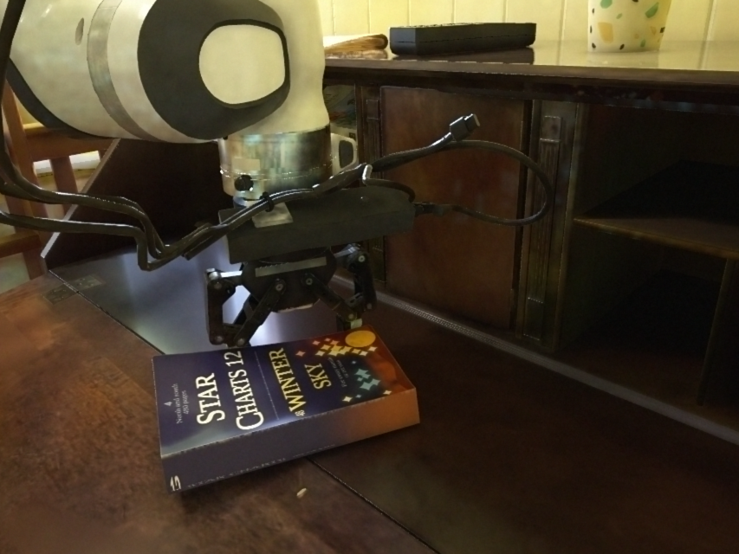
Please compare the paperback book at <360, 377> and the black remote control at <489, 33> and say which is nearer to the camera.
The paperback book.
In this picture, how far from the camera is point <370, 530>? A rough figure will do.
38 centimeters.
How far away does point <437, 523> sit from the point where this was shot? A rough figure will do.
38 centimeters.
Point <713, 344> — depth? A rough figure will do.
44 centimeters.
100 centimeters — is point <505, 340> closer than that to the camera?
Yes.
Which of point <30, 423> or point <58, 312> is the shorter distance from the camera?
Point <30, 423>.
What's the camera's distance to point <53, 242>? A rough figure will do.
79 centimeters.
